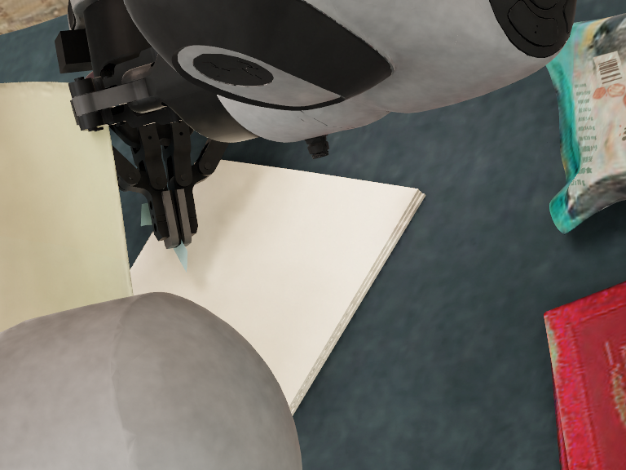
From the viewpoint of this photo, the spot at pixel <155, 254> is 48.4 inches away.
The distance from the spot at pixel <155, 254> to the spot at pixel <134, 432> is 29.8 inches.
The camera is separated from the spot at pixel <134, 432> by 18.8 inches.
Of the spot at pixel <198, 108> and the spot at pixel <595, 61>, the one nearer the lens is the spot at pixel <198, 108>.
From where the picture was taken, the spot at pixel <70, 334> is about 19.8 inches away.
